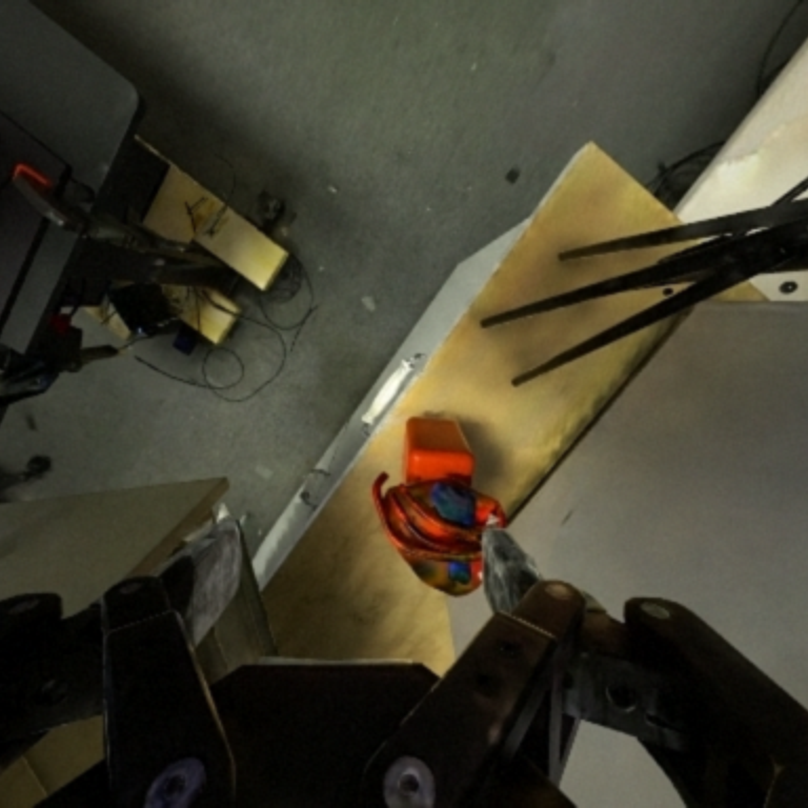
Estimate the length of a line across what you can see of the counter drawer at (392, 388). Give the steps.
True span ~ 12.9 cm
Edge pixels: (362, 431), (418, 353)
Apparent span = sqrt((418 - 362)**2 + (431 - 353)**2) = 96 px
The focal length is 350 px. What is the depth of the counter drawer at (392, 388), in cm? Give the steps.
Depth = focal length * true span / apparent span = 350 * 12.9 / 96 = 47.0 cm
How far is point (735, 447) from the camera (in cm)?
21.2
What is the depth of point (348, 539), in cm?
42.6
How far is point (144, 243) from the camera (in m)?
0.561
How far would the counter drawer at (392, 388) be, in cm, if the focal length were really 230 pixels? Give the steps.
Depth = focal length * true span / apparent span = 230 * 12.9 / 96 = 30.9 cm
